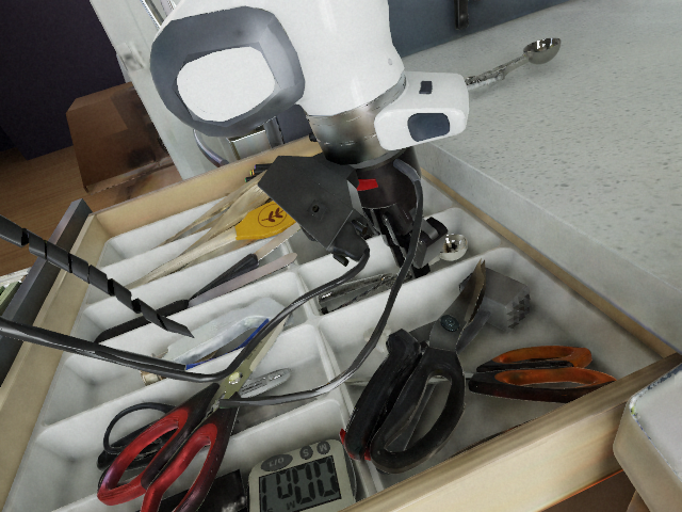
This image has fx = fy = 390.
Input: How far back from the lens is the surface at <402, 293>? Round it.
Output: It's roughly 41 cm from the lens.
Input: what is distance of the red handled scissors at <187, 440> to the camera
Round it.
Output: I'd say 31 cm.
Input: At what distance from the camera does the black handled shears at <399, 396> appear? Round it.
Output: It's roughly 30 cm from the lens.
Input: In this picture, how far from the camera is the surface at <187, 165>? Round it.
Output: The surface at <187, 165> sits about 206 cm away.
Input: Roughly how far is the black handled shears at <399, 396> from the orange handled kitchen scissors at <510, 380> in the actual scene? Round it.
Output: Approximately 9 cm.
